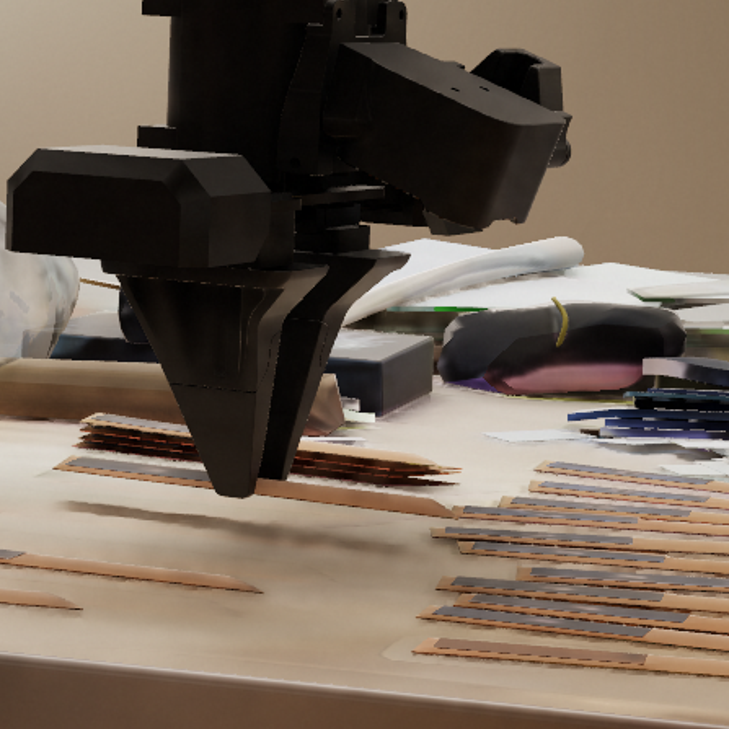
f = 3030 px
> what depth is the tan strip at (278, 486) at
No need to be exact. Spell it out.
Thirty-four inches
> Does pixel (525, 679) fall at a range of less than 10 inches from the camera?
No
> Based on this photo, what's the distance between pixel (677, 436) and the tan strip at (278, 486)? No need to be exact. Spell it out.
Nine inches
> whats closer to the camera pixel (726, 610) or pixel (706, 372)
Pixel (726, 610)
